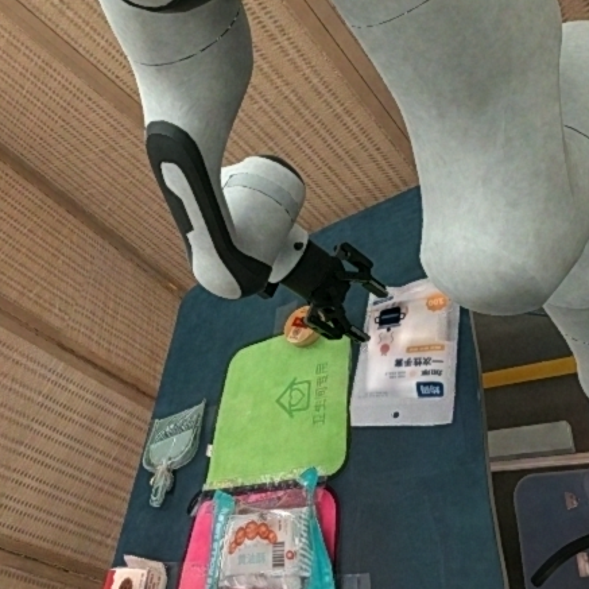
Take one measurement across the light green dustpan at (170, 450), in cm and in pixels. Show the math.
Real size ≈ 19.5 cm
Edge pixels: (159, 505), (178, 412)
Apparent size = sqrt((178 - 159)^2 + (505 - 412)^2) = 95 px
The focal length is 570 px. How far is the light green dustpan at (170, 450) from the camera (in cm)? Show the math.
Depth = focal length * real size / apparent size = 570 * 19.5 / 95 = 117.0 cm
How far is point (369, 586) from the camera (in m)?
0.707
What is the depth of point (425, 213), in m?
0.430
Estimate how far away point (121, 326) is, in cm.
176.5
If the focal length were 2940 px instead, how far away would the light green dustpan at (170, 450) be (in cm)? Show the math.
Depth = focal length * real size / apparent size = 2940 * 19.5 / 95 = 603.5 cm
